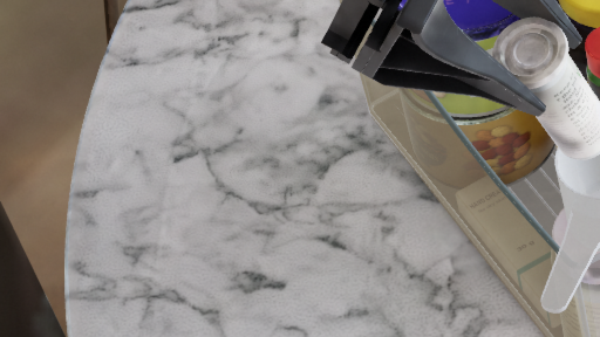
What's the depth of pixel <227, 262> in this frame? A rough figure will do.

1.3 m

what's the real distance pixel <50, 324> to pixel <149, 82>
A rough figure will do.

0.5 m

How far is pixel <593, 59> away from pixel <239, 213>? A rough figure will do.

0.3 m

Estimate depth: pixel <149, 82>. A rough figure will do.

1.4 m

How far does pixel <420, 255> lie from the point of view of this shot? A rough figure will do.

1.3 m

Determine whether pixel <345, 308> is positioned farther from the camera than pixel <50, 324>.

no

